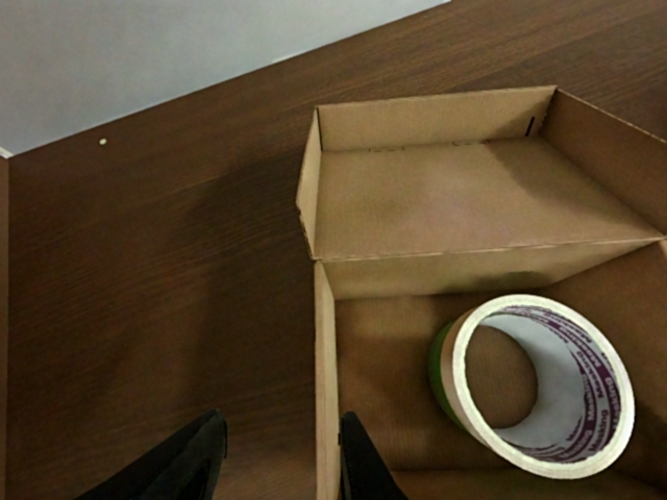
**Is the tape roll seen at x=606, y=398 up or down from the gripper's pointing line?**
down

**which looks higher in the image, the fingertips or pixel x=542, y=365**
pixel x=542, y=365

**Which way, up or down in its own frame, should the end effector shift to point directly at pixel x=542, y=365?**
down

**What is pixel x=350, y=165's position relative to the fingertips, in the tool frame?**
0.030 meters to the right, 0.089 meters up and 0.174 meters forward

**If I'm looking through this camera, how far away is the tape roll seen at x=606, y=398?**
0.154 meters

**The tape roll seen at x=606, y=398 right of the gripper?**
yes

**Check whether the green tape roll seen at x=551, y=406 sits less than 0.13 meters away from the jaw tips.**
no

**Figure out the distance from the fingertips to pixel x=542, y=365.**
0.215 meters

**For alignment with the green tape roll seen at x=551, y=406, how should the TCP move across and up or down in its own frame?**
0.165 meters to the right and 0.077 meters down

